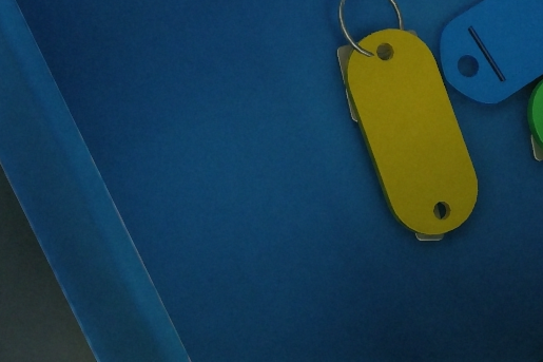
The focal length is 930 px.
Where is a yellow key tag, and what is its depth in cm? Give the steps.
Position in the image: (429, 167)
Edge pixels: (358, 125), (447, 93)
Size in pixels = sqrt((447 - 358)^2 + (125 - 93)^2) = 95 px
Real size ≈ 2.2 cm
Depth = focal length * real size / size in pixels = 930 * 2.2 / 95 = 21.5 cm
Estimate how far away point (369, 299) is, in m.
0.21
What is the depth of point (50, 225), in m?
0.09
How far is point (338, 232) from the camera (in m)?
0.21
